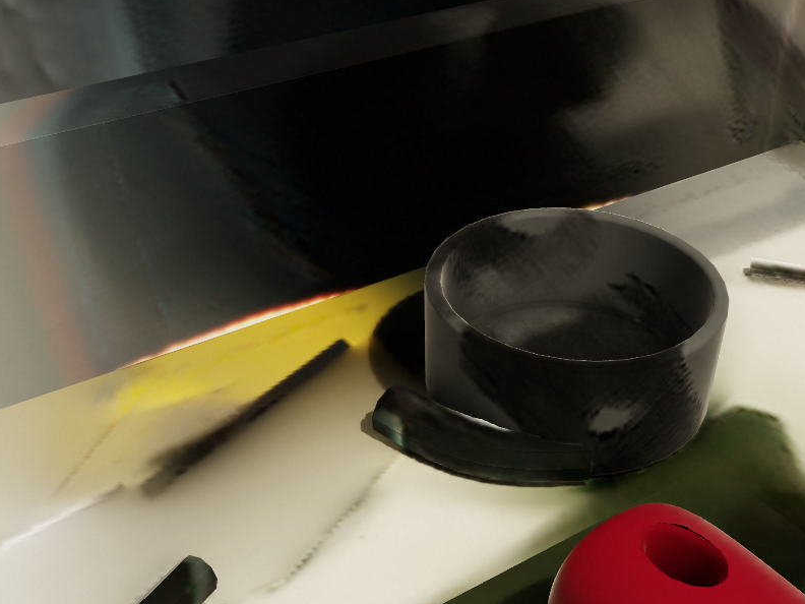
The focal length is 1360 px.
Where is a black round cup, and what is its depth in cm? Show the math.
Position in the image: (539, 356)
Edges: (424, 305), (715, 369)
Apparent size = √((715 - 424)² + (369 - 305)²) = 298 px
True size ≈ 5.2 cm
Depth = focal length · true size / apparent size = 1360 · 5.2 / 298 = 23.7 cm
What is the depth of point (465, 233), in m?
0.260
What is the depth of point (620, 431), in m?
0.232
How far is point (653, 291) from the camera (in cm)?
27.0
